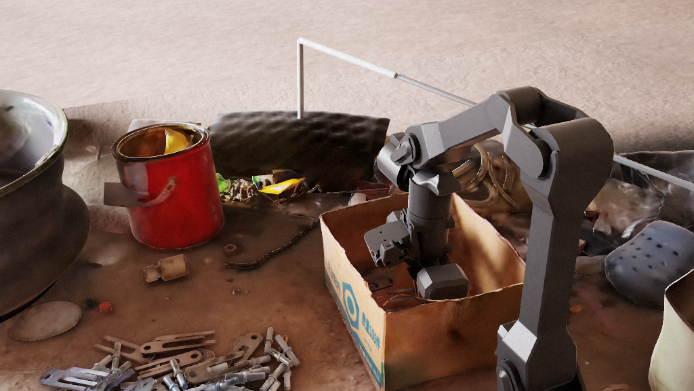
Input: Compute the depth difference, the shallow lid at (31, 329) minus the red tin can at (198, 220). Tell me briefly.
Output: Approximately -0.17 m.
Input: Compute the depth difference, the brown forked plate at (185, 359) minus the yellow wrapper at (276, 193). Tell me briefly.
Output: Approximately -0.33 m.
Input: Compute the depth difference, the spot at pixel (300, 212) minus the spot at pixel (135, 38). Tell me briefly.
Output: Approximately -0.77 m.
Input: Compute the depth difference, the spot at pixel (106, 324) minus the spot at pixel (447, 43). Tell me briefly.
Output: Approximately -1.04 m.
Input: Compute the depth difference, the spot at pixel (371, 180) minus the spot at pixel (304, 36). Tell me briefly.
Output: Approximately -0.69 m.
